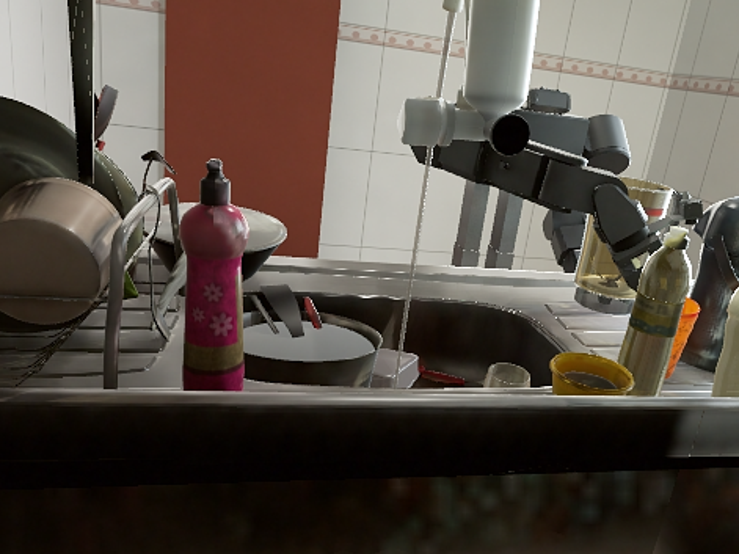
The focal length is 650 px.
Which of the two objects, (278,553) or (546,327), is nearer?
(546,327)

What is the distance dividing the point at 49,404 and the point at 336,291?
2.011ft

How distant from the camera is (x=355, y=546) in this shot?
57.84 inches

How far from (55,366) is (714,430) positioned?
2.524 feet

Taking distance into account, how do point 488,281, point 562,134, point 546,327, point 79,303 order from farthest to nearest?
point 562,134 > point 488,281 > point 546,327 > point 79,303

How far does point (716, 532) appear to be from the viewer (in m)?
1.432

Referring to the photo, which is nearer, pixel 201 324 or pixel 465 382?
pixel 201 324

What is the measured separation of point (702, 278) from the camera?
964 millimetres

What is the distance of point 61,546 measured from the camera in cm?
133.8

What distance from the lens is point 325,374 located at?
0.868 metres

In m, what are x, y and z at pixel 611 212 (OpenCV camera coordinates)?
(0.328, -0.088, 0.864)

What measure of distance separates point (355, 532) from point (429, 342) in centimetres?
54.1

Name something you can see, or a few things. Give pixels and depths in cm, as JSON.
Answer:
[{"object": "white tap", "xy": [513, 30], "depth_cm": 57.1}, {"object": "metal dish rack", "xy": [110, 350], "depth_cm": 66.6}, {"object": "beige mug", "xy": [35, 220], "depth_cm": 62.2}, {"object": "dish soap bottle", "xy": [667, 278], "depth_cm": 76.2}, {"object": "pink bottle", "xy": [215, 327], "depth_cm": 67.9}]

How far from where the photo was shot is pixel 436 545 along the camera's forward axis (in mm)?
1510

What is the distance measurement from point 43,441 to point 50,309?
131 mm

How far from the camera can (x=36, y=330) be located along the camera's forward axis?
0.804m

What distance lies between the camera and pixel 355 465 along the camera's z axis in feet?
2.182

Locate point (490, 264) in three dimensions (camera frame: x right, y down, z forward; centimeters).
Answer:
(31.8, -3.3, 168.9)
